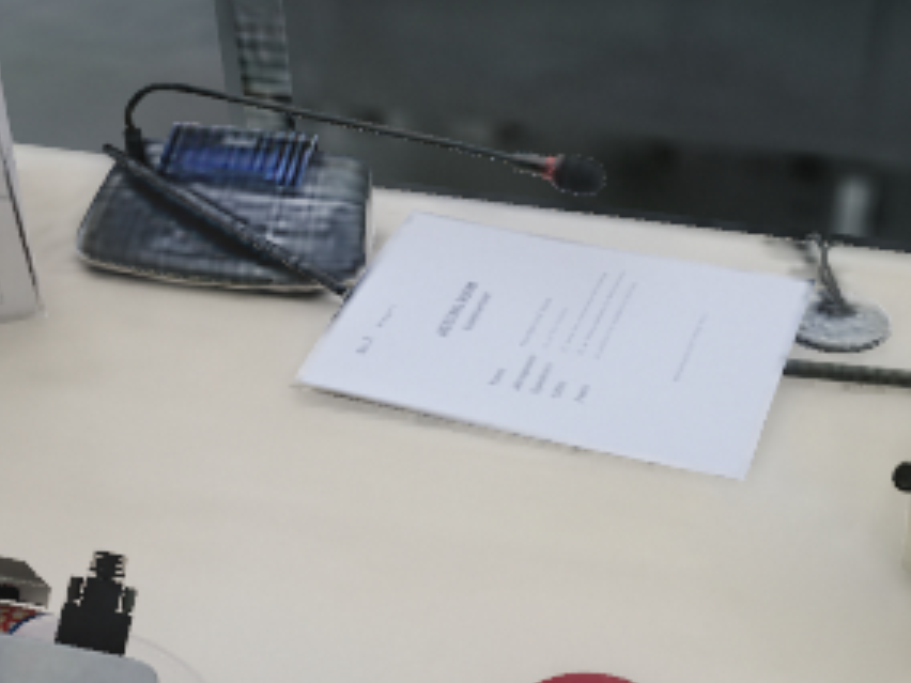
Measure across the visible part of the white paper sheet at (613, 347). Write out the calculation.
True span ~ 29.0 cm
Edges: (347, 294), (778, 380)
Span in the image = sqrt((778 - 347)**2 + (380 - 294)**2) = 439 px
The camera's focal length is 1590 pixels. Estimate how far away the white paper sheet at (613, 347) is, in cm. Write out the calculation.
Distance = focal length * true span / span in the image = 1590 * 29.0 / 439 = 105.0 cm
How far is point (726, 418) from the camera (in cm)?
97.4
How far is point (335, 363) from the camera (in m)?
1.02
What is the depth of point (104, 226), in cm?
114.3
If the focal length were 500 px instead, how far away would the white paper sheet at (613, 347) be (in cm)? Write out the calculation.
Distance = focal length * true span / span in the image = 500 * 29.0 / 439 = 33.0 cm
